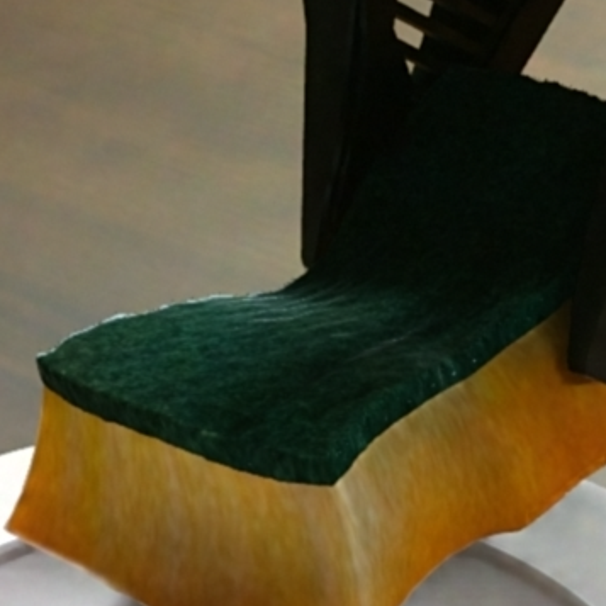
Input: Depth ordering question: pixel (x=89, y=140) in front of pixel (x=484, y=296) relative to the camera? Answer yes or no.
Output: No.
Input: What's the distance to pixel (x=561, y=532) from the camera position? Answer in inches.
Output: 22.2 inches.
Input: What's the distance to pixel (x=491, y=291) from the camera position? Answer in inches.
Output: 21.3 inches.
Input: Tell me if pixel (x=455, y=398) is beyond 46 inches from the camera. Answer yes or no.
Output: No.
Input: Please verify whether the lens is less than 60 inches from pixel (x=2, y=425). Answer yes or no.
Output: Yes.
